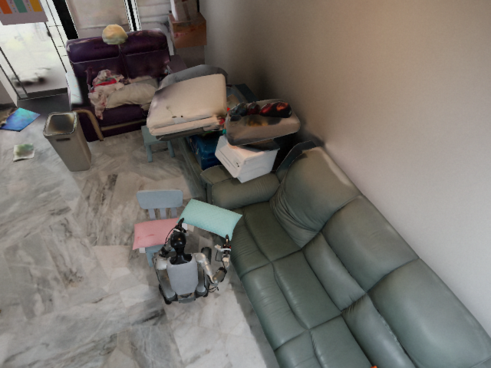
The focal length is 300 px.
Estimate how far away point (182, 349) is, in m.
2.300
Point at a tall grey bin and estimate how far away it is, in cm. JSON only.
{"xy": [74, 157], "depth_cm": 317.2}
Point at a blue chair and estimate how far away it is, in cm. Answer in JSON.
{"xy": [175, 195], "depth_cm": 249.8}
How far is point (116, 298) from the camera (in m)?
2.506
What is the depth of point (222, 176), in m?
2.656
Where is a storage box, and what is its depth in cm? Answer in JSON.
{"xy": [255, 156], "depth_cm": 243.1}
